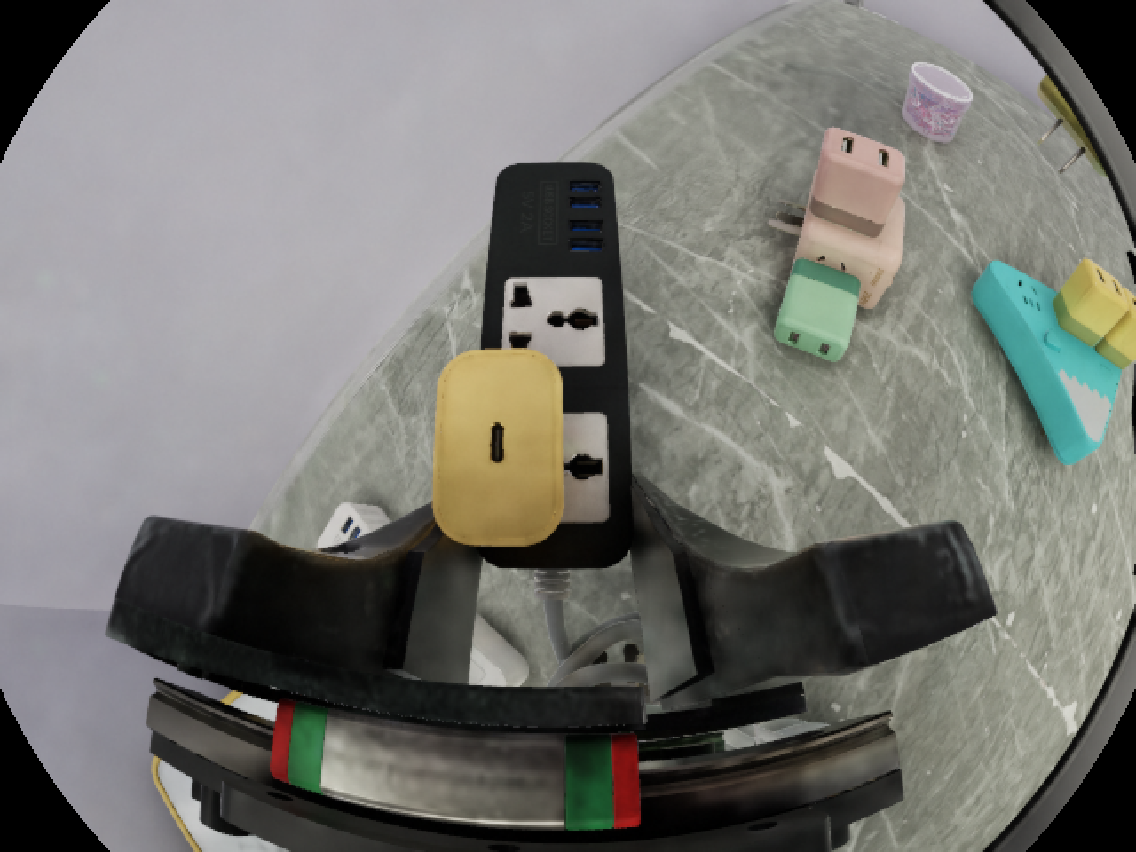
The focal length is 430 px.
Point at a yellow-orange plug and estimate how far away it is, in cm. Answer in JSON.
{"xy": [480, 396], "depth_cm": 9.1}
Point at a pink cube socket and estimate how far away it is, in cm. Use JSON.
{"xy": [867, 256], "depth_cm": 17.3}
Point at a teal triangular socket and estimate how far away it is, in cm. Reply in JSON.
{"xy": [1032, 316], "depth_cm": 14.4}
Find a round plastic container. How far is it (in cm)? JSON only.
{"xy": [929, 112], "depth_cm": 19.9}
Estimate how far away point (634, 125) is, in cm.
30.5
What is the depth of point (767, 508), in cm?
21.0
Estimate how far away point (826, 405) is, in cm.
21.3
